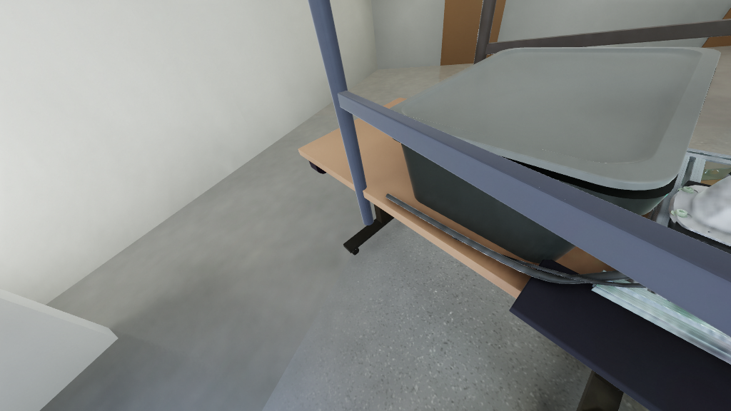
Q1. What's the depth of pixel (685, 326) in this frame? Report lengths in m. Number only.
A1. 0.276

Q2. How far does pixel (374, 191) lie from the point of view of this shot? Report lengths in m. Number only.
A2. 0.623

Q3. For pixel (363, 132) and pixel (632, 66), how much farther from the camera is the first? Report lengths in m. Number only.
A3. 0.472

